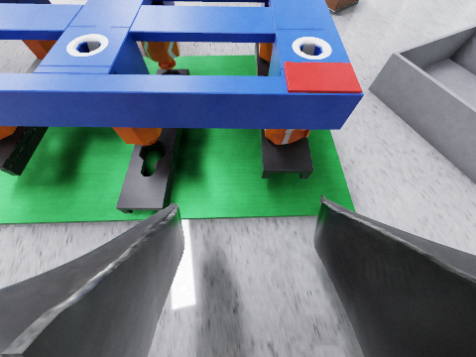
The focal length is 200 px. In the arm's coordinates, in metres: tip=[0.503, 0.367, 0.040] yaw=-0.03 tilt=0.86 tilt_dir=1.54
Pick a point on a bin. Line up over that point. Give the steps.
Bin: at (471, 123)
Spot straight below the gripper: (247, 232)
Gap right in the image: about 0.147 m
Gap up in the image: about 0.064 m
Image right, in the arm's axes = (cos(yaw), sin(yaw)) = (cos(-0.03), sin(-0.03)) = (1.000, -0.030)
Image up, in the arm's axes = (-sin(yaw), cos(yaw)) = (0.030, 1.000)
Move = gap right * image right + gap up * image up = 0.147 * (1.000, -0.030) + 0.064 * (0.030, 1.000) = (0.149, 0.060) m
Goal = tip + move = (0.503, 0.367) + (0.149, 0.060) = (0.652, 0.427) m
Length of the move = sqrt(0.149^2 + 0.060^2) = 0.161 m
Lined up already (within 0.02 m)? 0.161 >= 0.02, so no
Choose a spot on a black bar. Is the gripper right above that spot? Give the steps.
Black bar: at (275, 160)
Spot straight below the gripper: (247, 232)
Gap right in the image: about 0.015 m
Gap up in the image: about 0.033 m
Image right, in the arm's axes = (cos(yaw), sin(yaw)) = (cos(-0.03), sin(-0.03)) = (1.000, -0.030)
Image up, in the arm's axes = (-sin(yaw), cos(yaw)) = (0.030, 1.000)
Move = gap right * image right + gap up * image up = 0.015 * (1.000, -0.030) + 0.033 * (0.030, 1.000) = (0.016, 0.033) m
Goal = tip + move = (0.503, 0.367) + (0.016, 0.033) = (0.519, 0.400) m
Length of the move = sqrt(0.016^2 + 0.033^2) = 0.037 m
Lined up (within 0.02 m)? 0.037 >= 0.02, so no
